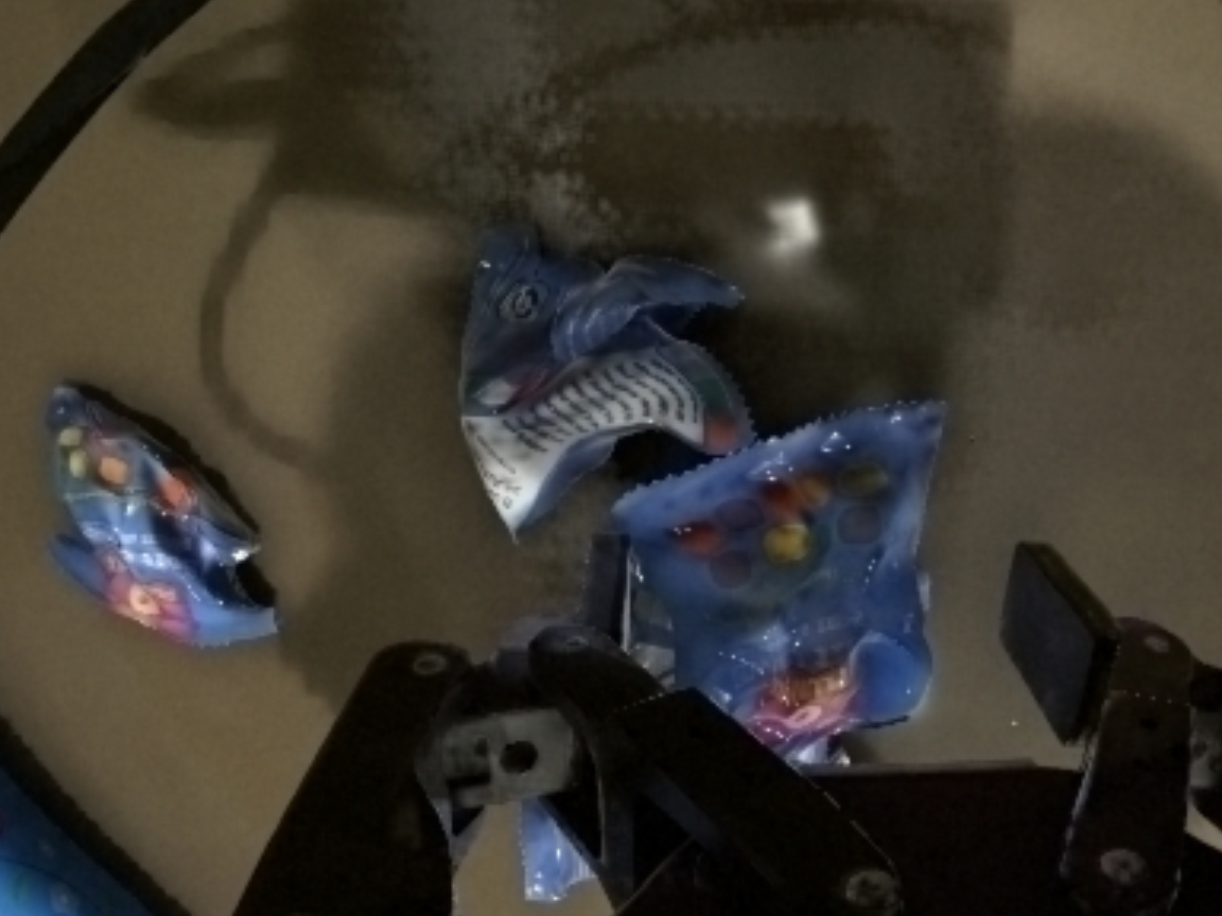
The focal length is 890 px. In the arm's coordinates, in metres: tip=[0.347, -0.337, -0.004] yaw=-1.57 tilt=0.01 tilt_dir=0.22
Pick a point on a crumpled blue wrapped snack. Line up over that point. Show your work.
Crumpled blue wrapped snack: at (615, 370)
Going straight down, the gripper lands at: (814, 551)
Offset right in the picture ≈ -0.040 m
Offset up in the picture ≈ 0.035 m
Picture right, in the arm's axes = (cos(yaw), sin(yaw)) = (cos(-1.57), sin(-1.57)) = (0.001, -1.000)
Picture up, in the arm's axes = (-sin(yaw), cos(yaw)) = (1.000, 0.001)
Move = offset right · picture right + offset up · picture up = -0.040 · (0.001, -1.000) + 0.035 · (1.000, 0.001) = (0.035, 0.040) m
New position = tip + move = (0.347, -0.337) + (0.035, 0.040) = (0.382, -0.297) m
Length of the move = √(0.035² + 0.040²) = 0.053 m
Lined up already (within 0.02 m)? 0.053 ≥ 0.02, so no
